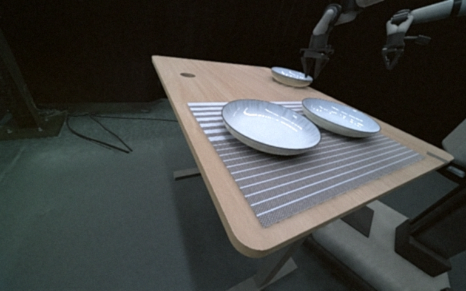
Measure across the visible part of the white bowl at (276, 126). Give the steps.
Real span: about 17.6 cm
Opposite edges: (221, 111), (318, 143)
Span in pixels = sqrt((318 - 221)^2 + (143 - 111)^2) = 102 px
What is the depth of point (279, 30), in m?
1.84
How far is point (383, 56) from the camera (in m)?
0.77
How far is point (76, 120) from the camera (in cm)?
135.6
